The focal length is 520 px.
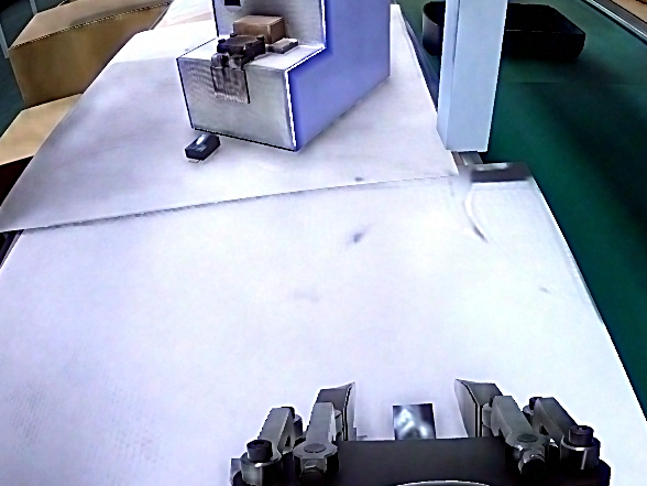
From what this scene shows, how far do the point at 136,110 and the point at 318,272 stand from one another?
0.342 meters

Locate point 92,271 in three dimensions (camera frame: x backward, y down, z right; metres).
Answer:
(-0.352, 0.017, -0.167)

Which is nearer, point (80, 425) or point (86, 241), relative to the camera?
point (80, 425)

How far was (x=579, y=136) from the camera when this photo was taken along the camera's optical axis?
1.500ft

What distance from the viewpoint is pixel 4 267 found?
0.372m

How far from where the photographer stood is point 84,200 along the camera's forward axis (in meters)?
0.420

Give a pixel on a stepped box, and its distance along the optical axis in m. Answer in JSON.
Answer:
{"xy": [300, 74], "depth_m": 0.399}

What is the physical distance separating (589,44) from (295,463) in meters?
0.755

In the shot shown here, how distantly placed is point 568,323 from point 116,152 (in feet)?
1.378

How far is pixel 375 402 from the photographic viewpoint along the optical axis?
251 millimetres

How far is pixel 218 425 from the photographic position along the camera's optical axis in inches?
9.86

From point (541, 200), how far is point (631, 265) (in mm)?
82

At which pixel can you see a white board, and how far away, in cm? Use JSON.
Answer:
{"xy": [85, 162], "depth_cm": 47.1}

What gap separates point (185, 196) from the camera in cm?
40.3

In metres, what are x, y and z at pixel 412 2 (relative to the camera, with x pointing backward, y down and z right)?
(-0.826, -0.417, 0.139)

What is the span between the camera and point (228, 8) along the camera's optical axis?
44.3 centimetres

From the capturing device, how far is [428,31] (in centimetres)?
61.4

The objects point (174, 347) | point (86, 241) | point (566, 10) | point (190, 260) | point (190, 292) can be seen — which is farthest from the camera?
point (566, 10)

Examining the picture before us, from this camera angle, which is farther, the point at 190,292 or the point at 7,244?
the point at 7,244
